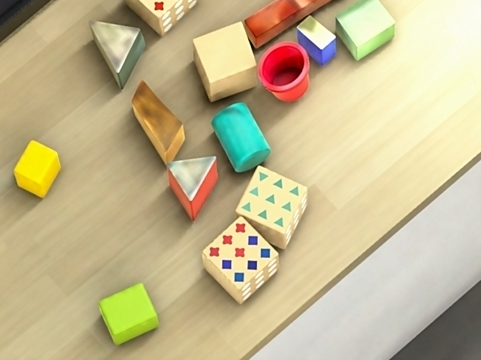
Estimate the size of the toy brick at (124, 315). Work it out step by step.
Actual size ~ 5.1 cm
Edge pixels: (105, 324), (151, 303)
Apparent size = sqrt((151 - 105)**2 + (324 - 303)**2) = 51 px
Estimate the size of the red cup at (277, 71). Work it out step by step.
Actual size ~ 5.2 cm
Edge pixels: (258, 71), (307, 71)
Apparent size = 307 - 258 = 49 px
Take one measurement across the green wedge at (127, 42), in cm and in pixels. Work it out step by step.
Actual size ~ 4.7 cm
Edge pixels: (103, 56), (142, 35)
Apparent size = sqrt((142 - 103)**2 + (56 - 35)**2) = 44 px
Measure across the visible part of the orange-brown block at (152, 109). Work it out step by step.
Actual size ~ 8.0 cm
Edge pixels: (138, 86), (178, 150)
Apparent size = sqrt((178 - 138)**2 + (150 - 86)**2) = 75 px
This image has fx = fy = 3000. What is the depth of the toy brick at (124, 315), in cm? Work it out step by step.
Depth = focal length * actual size / apparent size = 3000 * 5.1 / 51 = 300.0 cm
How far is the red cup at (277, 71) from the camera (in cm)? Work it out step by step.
Depth = focal length * actual size / apparent size = 3000 * 5.2 / 49 = 318.4 cm
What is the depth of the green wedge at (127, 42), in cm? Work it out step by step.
Depth = focal length * actual size / apparent size = 3000 * 4.7 / 44 = 320.5 cm
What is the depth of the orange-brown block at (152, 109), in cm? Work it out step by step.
Depth = focal length * actual size / apparent size = 3000 * 8.0 / 75 = 320.0 cm
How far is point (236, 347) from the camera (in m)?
3.075
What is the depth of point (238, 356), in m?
3.071
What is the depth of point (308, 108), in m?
3.165
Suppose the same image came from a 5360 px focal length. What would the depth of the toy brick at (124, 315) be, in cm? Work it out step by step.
Depth = focal length * actual size / apparent size = 5360 * 5.1 / 51 = 536.0 cm
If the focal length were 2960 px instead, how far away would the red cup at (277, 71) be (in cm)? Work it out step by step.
Depth = focal length * actual size / apparent size = 2960 * 5.2 / 49 = 314.1 cm
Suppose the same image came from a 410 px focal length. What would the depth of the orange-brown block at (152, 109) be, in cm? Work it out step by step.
Depth = focal length * actual size / apparent size = 410 * 8.0 / 75 = 43.7 cm
